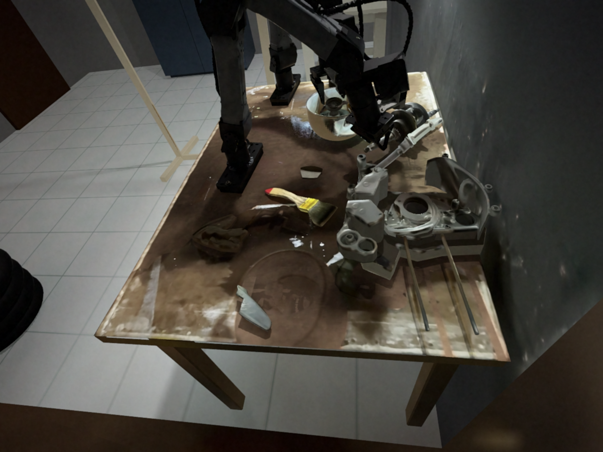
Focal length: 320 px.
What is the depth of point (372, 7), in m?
1.819
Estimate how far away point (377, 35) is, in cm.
190.4
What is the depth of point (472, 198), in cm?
64.0
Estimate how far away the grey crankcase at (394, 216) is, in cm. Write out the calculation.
True size: about 25.9 cm
Edges: (345, 208), (485, 233)
Size in the image = sqrt((485 - 345)^2 + (233 - 208)^2) = 142 px
Distance from the camera = focal length * true size / size in the image = 320 * 25.9 / 142 = 58.4 cm
